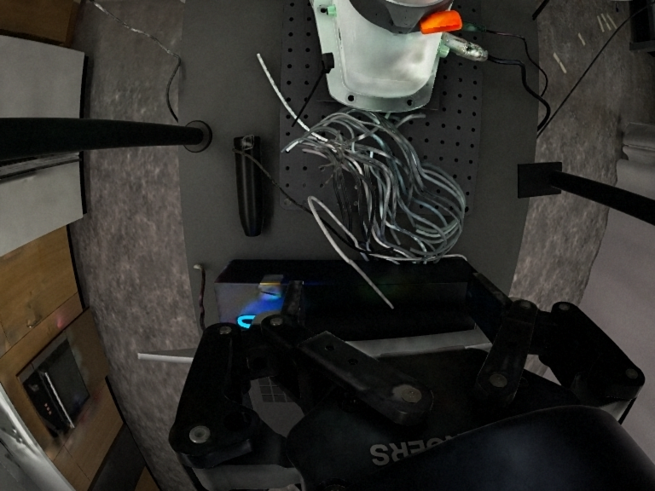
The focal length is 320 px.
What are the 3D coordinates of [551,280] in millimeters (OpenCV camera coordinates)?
(1352, 214, 1577)

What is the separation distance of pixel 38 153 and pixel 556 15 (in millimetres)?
2031

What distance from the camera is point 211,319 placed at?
0.553m

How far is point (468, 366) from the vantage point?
86mm

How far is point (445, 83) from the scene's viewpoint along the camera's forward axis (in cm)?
40.7

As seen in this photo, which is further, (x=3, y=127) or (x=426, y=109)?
(x=426, y=109)

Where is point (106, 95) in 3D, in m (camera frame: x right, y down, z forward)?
(-1.102, -0.750, 1.185)

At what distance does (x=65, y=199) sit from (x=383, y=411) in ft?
5.516

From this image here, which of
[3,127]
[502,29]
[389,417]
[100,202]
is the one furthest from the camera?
[100,202]

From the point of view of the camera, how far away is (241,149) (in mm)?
417

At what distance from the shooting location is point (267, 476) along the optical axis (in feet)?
0.203

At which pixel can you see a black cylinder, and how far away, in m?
(243,167), 0.426 m

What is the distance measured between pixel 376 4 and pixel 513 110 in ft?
1.070

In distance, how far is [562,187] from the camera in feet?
1.409

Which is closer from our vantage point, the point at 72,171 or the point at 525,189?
the point at 525,189

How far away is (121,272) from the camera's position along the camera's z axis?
151.6 centimetres

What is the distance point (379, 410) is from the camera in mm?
69

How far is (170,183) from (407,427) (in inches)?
60.52
